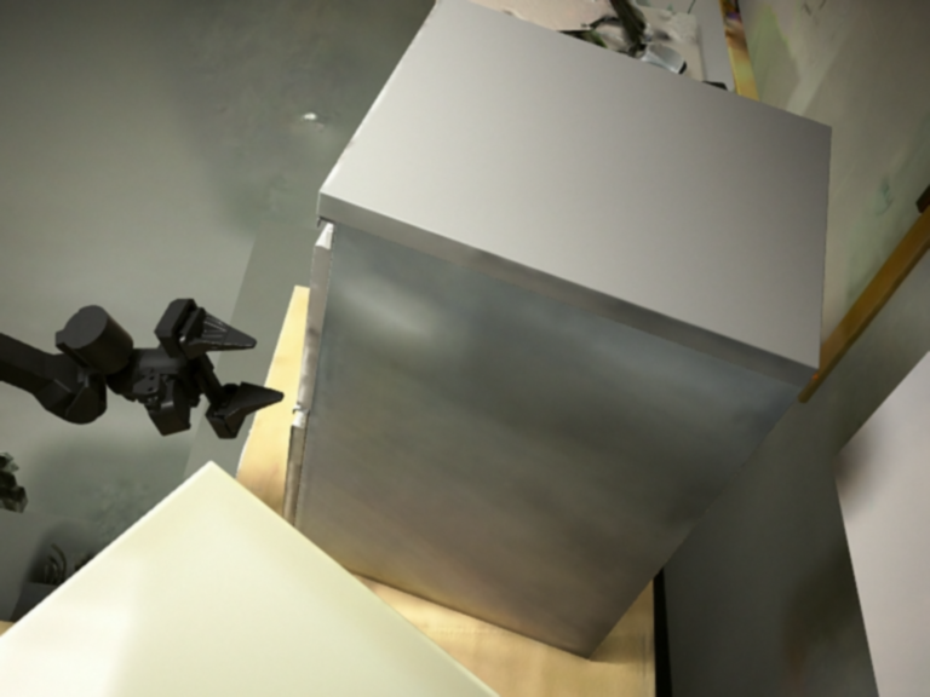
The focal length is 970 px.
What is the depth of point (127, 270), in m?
2.773
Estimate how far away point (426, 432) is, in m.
1.072
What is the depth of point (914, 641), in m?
0.856
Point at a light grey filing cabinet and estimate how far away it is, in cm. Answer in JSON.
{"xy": [606, 211], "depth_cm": 91.6}
